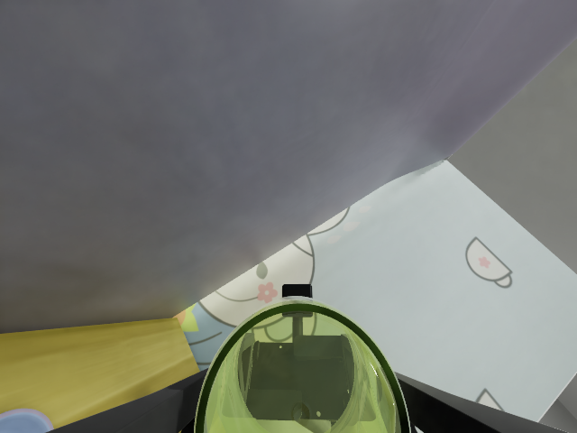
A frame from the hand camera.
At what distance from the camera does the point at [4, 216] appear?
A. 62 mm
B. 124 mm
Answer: B. 124 mm
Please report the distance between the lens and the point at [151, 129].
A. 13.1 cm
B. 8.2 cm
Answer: A. 13.1 cm
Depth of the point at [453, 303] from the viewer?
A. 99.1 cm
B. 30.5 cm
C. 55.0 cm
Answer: C. 55.0 cm
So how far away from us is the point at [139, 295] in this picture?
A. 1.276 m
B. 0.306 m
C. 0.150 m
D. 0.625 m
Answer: B. 0.306 m
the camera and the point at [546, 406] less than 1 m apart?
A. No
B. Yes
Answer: B. Yes
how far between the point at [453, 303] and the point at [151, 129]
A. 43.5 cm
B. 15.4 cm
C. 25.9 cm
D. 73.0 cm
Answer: D. 73.0 cm
